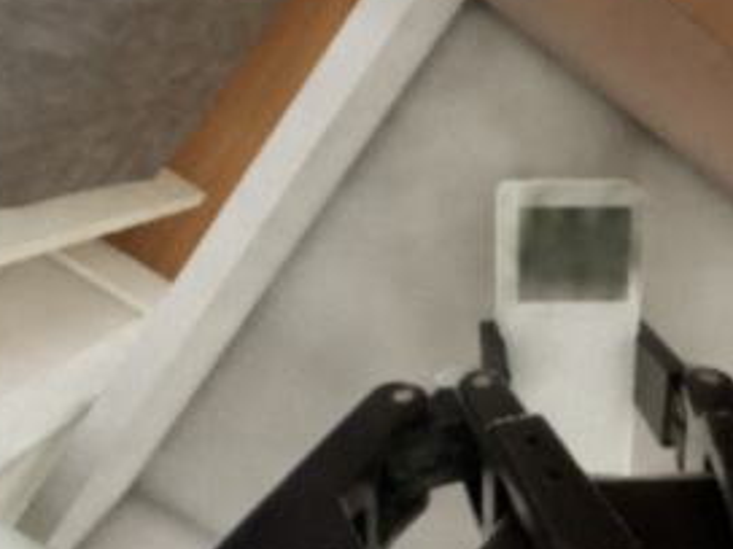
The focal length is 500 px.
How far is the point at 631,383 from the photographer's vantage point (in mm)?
139

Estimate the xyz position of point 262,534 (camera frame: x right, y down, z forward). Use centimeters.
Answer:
(-1.2, 3.6, 8.4)

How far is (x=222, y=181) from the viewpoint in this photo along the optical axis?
2.500 ft

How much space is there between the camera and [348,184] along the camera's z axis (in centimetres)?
19.9

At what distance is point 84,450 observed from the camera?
0.537 ft

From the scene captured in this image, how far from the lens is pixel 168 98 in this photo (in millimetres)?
457

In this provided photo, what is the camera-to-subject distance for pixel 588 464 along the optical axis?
0.149 meters

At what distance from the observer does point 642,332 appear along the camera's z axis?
0.136 metres

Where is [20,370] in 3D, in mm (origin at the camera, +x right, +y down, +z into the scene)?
(-311, 79, 596)

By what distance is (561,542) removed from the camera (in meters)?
0.066

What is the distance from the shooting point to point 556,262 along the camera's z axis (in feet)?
0.433

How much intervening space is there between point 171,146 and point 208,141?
0.234 metres

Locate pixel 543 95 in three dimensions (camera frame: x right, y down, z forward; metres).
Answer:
(0.071, -0.071, 0.172)
